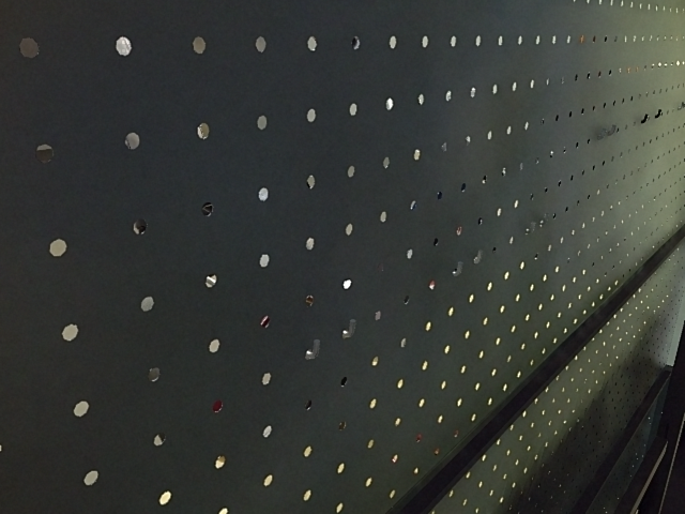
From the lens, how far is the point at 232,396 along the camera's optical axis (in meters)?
0.23

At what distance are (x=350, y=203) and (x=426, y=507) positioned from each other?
0.672 ft

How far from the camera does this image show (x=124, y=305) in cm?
18.5

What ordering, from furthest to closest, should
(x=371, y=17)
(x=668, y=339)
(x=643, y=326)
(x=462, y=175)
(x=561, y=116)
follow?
1. (x=668, y=339)
2. (x=643, y=326)
3. (x=561, y=116)
4. (x=462, y=175)
5. (x=371, y=17)

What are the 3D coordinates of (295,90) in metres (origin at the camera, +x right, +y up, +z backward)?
(-0.016, 0.059, -0.219)

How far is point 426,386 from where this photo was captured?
36.4 centimetres

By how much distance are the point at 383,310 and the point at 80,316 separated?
160 mm

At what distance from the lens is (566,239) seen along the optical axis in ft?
1.65

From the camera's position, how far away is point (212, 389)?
0.733 feet

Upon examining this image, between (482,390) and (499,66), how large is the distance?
221 mm

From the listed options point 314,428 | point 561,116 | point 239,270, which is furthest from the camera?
point 561,116

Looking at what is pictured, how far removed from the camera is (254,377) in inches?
9.45

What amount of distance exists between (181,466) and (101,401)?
1.90 inches

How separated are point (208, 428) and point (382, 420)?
5.07 inches

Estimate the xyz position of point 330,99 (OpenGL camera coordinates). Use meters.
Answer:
(-0.005, 0.060, -0.235)

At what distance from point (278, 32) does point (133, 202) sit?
0.248 feet

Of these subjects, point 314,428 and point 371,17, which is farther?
point 314,428

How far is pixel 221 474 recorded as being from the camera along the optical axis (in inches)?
9.40

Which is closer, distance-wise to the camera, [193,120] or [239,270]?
[193,120]

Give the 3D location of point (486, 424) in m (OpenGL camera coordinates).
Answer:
(0.104, -0.121, -0.449)

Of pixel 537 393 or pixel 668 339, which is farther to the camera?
pixel 668 339

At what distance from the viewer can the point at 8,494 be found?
17.0 cm

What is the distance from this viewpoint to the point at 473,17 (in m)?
0.30
